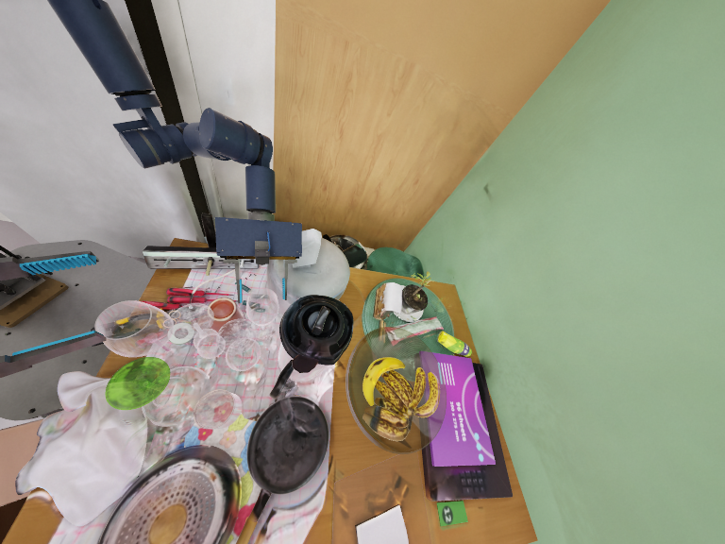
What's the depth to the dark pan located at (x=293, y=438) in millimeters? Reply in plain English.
Estimated at 493 mm.
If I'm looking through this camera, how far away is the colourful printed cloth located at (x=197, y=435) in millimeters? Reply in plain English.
Maybe 465 mm.
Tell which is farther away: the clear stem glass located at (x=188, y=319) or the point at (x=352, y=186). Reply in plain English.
I think the point at (x=352, y=186).
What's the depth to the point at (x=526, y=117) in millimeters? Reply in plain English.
Somewhere near 795 mm.
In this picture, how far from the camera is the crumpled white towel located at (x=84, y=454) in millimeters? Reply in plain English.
About 384 mm.
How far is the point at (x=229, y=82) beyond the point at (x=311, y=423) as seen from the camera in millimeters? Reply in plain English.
199 mm farther.
